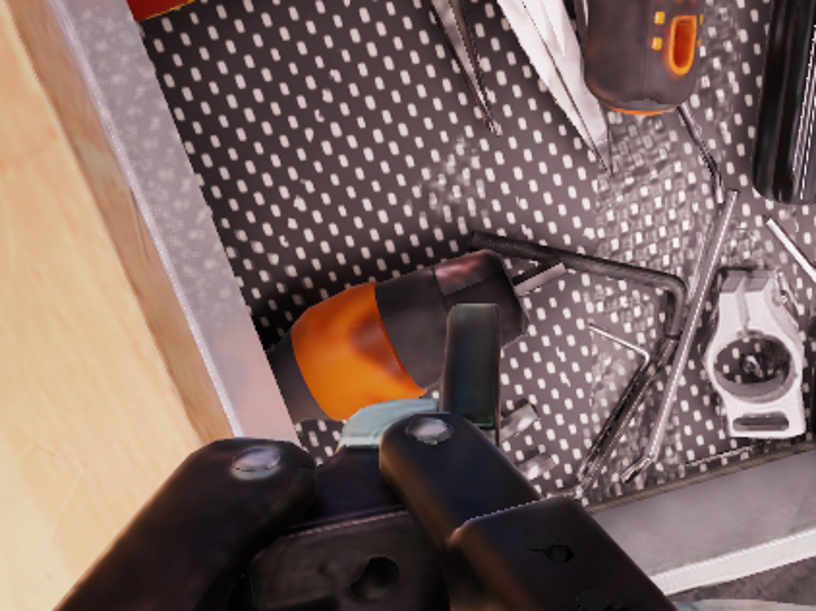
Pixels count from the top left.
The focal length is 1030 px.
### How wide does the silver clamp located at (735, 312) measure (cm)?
3.1 cm

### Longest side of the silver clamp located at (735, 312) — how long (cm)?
5.3 cm

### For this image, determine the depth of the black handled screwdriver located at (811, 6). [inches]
10.5 in

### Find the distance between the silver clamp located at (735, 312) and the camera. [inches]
12.1 in

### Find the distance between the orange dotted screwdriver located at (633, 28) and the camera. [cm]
25.9 cm

